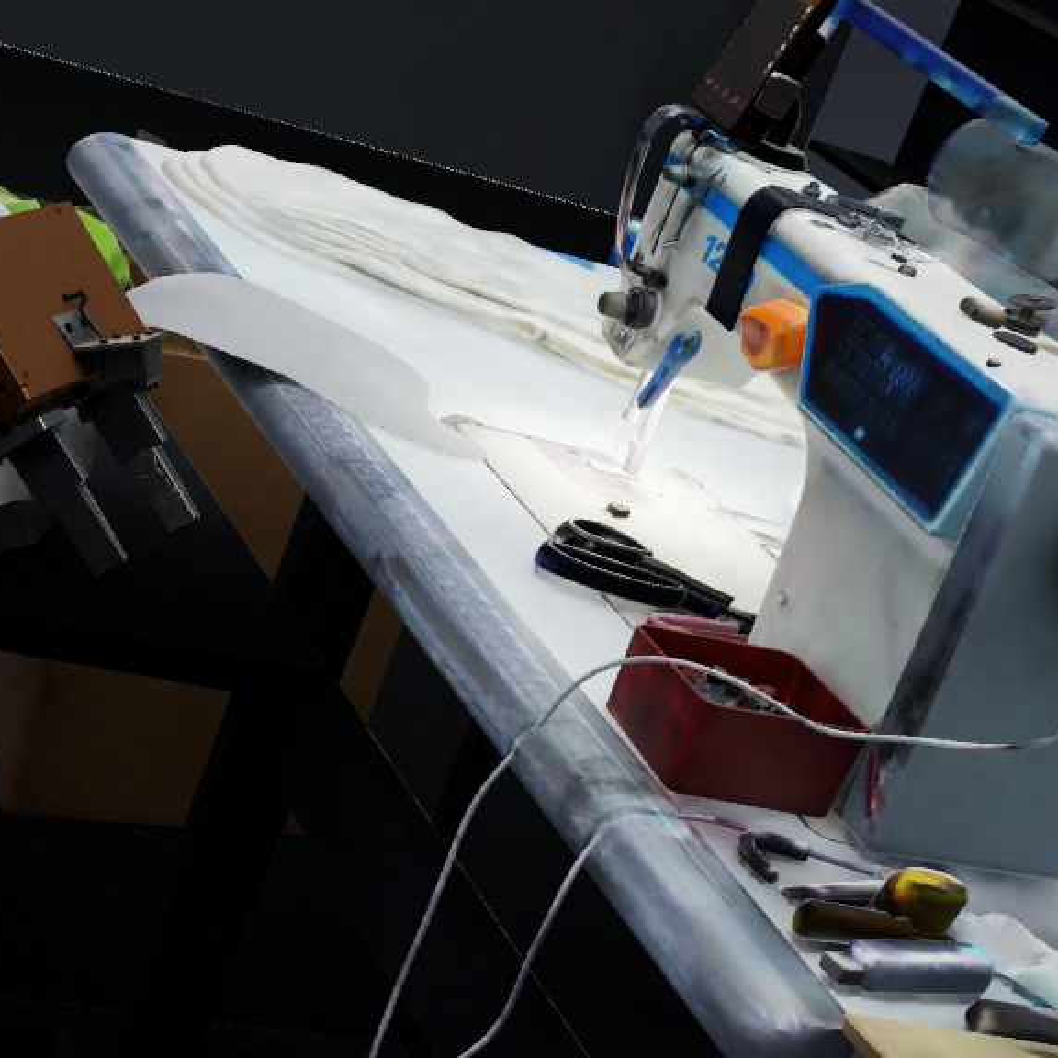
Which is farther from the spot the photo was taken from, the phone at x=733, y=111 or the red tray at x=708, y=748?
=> the phone
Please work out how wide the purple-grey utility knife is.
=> approx. 0.02 meters
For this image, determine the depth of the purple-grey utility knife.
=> approx. 1.24 meters
